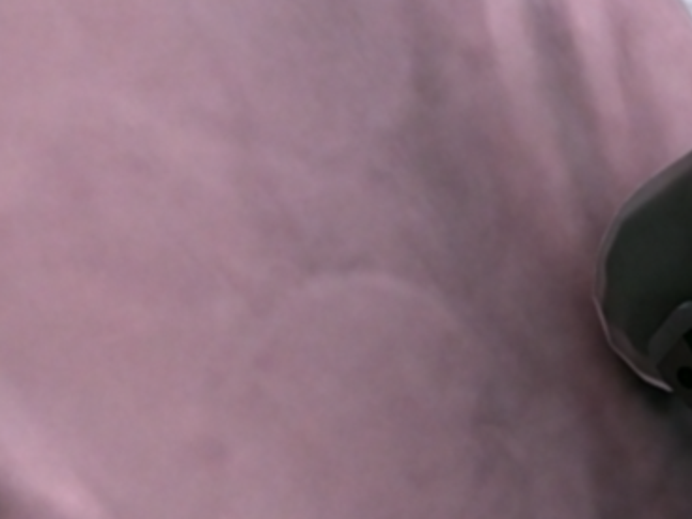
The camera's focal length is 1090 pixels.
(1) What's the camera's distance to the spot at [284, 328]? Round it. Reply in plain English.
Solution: The camera sees the spot at [284, 328] at a depth of 27 cm.
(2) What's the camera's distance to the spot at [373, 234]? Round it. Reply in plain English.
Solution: The camera sees the spot at [373, 234] at a depth of 30 cm.
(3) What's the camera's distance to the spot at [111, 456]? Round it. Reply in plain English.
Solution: The camera sees the spot at [111, 456] at a depth of 24 cm.
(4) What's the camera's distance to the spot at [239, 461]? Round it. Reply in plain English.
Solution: The camera sees the spot at [239, 461] at a depth of 25 cm.
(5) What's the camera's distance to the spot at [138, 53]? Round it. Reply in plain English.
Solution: The camera sees the spot at [138, 53] at a depth of 28 cm.
